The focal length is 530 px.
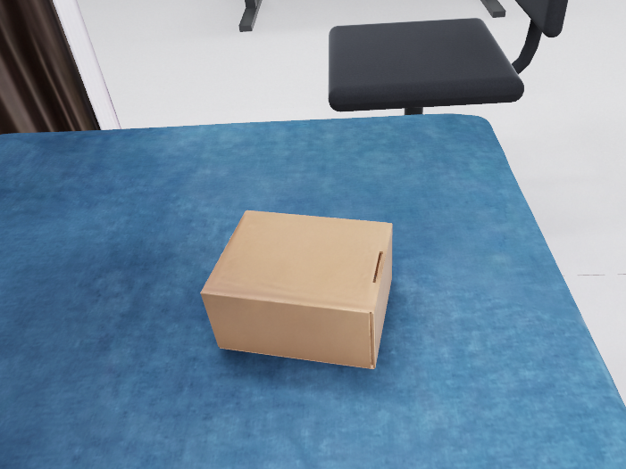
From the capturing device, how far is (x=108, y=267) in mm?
467

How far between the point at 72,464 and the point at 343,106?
1005mm

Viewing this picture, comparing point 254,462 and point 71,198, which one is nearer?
point 254,462

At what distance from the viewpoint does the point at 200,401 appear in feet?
1.17

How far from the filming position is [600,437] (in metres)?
0.31

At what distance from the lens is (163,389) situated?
0.37 m

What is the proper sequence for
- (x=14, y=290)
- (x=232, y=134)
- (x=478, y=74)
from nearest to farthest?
1. (x=14, y=290)
2. (x=232, y=134)
3. (x=478, y=74)

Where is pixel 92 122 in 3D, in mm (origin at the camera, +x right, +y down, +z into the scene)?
(-420, -216, 1041)

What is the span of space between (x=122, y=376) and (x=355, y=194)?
0.26 meters

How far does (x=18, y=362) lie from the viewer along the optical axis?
1.307ft

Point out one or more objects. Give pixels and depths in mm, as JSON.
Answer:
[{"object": "brown cardboard box", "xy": [277, 268], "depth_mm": 359}, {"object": "office chair", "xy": [440, 54], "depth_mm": 1307}]

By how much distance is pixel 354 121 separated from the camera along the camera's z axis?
2.042 ft

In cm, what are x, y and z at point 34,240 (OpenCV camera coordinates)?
(-25.4, 0.5, 50.5)

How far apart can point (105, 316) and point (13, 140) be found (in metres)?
0.35

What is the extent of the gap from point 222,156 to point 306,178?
0.11 meters

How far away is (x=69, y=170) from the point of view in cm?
59.2

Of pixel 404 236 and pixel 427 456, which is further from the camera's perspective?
pixel 404 236

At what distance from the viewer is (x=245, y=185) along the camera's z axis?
21.36 inches
